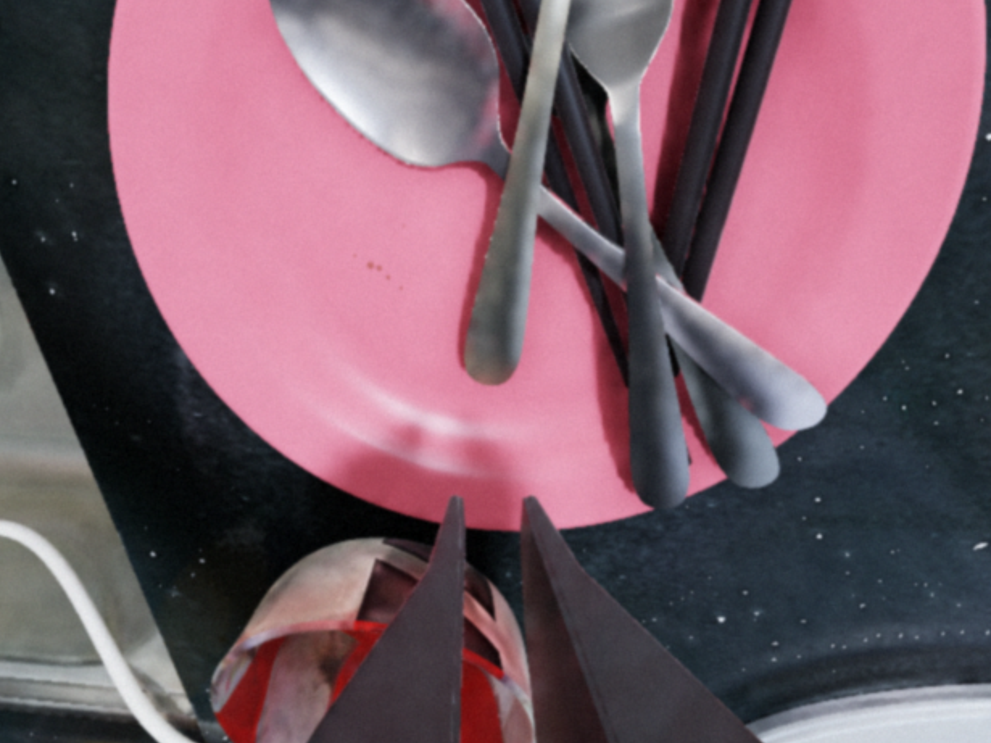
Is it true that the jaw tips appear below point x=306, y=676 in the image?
No.
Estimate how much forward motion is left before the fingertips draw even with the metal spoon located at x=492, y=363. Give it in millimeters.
It's 68mm.
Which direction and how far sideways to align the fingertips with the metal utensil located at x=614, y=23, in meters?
Approximately 0.028m right.
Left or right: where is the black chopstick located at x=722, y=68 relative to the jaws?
Going by the photo, right.
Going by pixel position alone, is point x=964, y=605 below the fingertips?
Yes.
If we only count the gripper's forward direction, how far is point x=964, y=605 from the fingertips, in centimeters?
Around 9.3cm forward.
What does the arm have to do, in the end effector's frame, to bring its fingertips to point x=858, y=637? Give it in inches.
It's 7.1in right, 5.0in down and 4.0in forward in the gripper's frame.
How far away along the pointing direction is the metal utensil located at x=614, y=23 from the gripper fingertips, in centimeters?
About 4.9cm, forward only.
